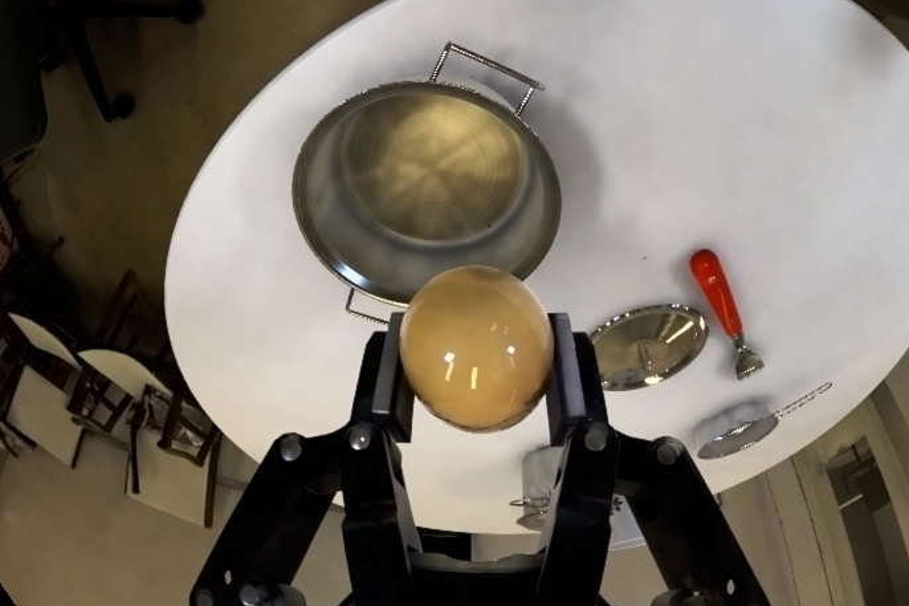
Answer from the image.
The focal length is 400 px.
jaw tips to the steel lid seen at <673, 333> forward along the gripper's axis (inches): 2.7
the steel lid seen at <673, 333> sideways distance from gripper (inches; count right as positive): +5.1
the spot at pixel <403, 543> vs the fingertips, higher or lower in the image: lower
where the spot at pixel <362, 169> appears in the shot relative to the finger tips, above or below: above
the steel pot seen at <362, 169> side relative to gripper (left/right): left
